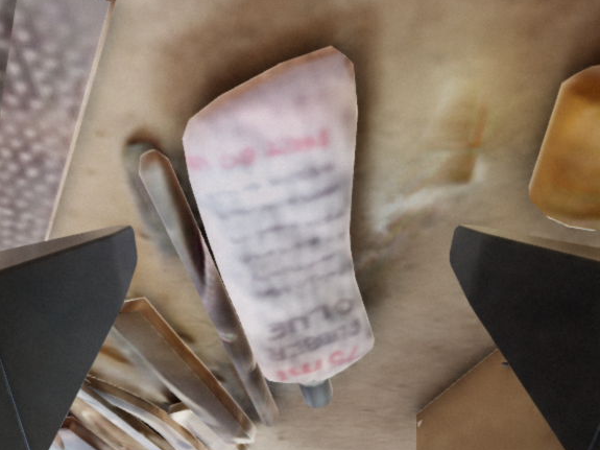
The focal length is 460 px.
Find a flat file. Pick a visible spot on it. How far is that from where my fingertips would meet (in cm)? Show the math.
Where the fingertips would meet: pixel (293, 239), depth ≈ 11.3 cm
Flat file: pixel (57, 36), depth ≈ 14.0 cm
Forward = object depth - fingertip depth = 14.0 - 11.3 = 2.7 cm
Right of the fingertips ≈ -7.1 cm
Down from the fingertips ≈ -6.0 cm
Total distance = √(forward² + right² + down²) = √(2.7² + (-7.1)² + (-6.0)²) = 9.7 cm
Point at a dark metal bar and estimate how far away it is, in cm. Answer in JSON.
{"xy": [156, 171], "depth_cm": 15.6}
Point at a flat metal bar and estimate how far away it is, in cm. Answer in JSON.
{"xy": [143, 432], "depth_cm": 27.8}
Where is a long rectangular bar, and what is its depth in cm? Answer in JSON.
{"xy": [158, 349], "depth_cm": 22.3}
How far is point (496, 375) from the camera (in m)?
0.19
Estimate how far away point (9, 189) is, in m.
0.18
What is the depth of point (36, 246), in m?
0.08
